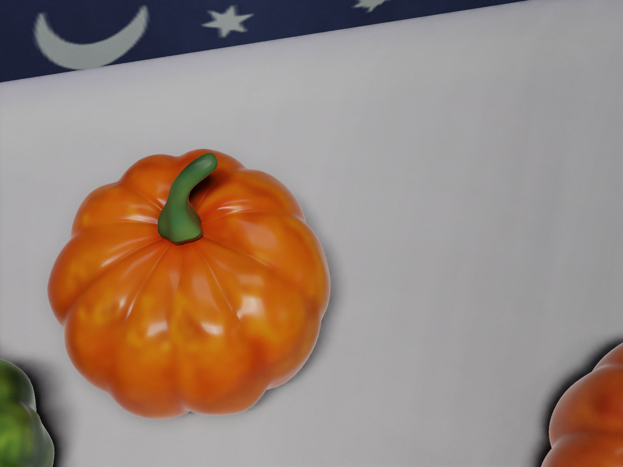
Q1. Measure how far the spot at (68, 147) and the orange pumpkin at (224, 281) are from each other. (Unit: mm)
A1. 114 mm

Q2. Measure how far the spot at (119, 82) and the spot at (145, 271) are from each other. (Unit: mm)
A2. 119 mm

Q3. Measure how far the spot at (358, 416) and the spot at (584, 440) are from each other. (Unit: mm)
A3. 77 mm

